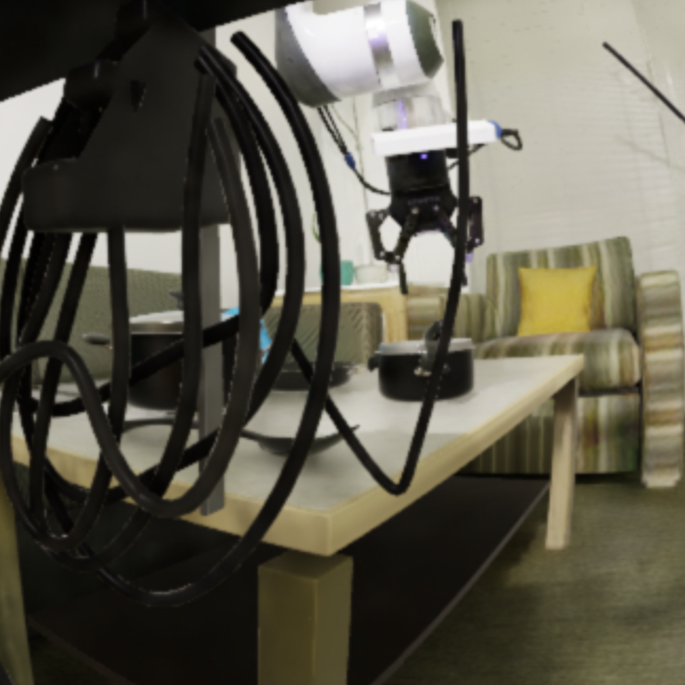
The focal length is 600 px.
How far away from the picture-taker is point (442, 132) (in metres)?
0.59

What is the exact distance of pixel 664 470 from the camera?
1.59 metres

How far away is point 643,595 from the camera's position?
103.0 centimetres

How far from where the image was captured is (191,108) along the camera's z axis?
242mm

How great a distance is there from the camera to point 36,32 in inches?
9.19

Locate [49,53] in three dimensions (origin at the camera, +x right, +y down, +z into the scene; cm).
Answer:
(-14.9, -14.8, 25.8)

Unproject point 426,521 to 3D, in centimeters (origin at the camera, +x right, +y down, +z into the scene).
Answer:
(17.4, 35.4, 116.1)

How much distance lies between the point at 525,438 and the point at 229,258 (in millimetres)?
1425

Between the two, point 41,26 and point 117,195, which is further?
point 41,26

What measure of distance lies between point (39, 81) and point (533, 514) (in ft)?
5.30

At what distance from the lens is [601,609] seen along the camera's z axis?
1009mm

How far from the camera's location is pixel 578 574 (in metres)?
1.18

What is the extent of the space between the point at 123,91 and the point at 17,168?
55 mm

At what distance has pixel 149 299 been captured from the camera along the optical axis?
1808 mm

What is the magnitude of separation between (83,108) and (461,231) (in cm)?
14.9

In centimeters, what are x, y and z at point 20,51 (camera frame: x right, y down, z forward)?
(-16.3, -14.7, 24.9)

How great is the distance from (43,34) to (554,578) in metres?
1.30

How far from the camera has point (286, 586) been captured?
0.40m

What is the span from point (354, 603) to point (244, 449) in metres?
0.38
